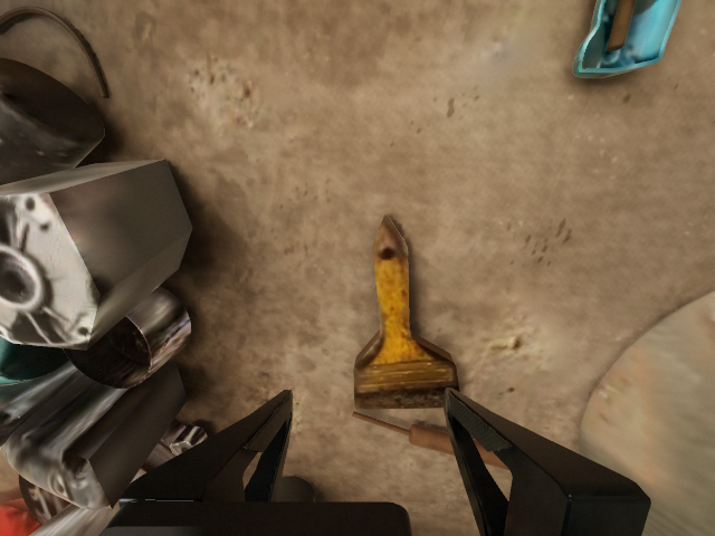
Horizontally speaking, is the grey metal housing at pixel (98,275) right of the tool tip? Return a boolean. false
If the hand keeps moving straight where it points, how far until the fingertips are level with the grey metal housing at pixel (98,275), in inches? 1.0 in from the fingertips.
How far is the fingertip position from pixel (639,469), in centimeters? Roughly 23.3 cm.
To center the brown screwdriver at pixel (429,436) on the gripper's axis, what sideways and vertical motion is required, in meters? To center the brown screwdriver at pixel (429,436) on the tool axis, the gripper moves 0.064 m to the right and 0.114 m down.
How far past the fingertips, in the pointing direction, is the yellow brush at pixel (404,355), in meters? Close to 0.091 m.
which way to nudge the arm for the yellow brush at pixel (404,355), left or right Looks like right.
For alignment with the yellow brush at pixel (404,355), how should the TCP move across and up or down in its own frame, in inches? It's 1.4 in to the right and 1.0 in down.
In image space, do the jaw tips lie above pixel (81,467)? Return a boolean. True.
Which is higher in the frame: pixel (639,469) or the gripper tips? The gripper tips are higher in the frame.
